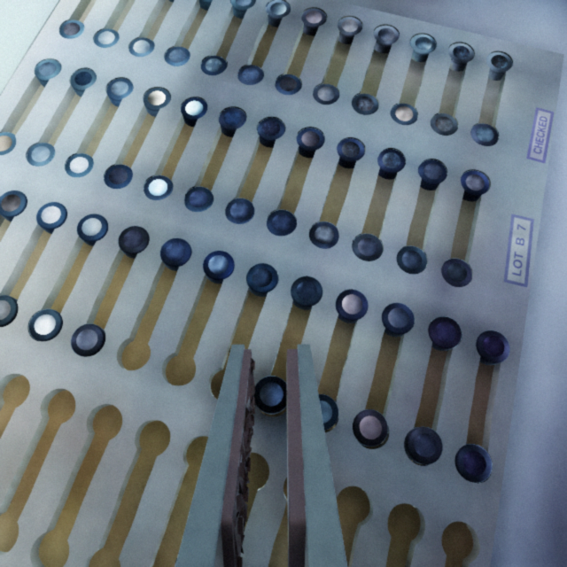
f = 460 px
- measured depth of the small dark disc seen at column 466, row 465: 5.4 inches
- point column 349, row 560 or point column 460, row 180 farther away: Point column 460, row 180
- viewer distance to point column 445, row 563: 5.1 inches
- distance between the dark peg seen at column 348, row 300 and point column 54, row 20: 6.7 inches
- estimated depth of the dark peg seen at column 348, row 300: 6.0 inches
- depth reading for point column 412, row 161: 6.8 inches
- depth at point column 54, row 20: 7.6 inches
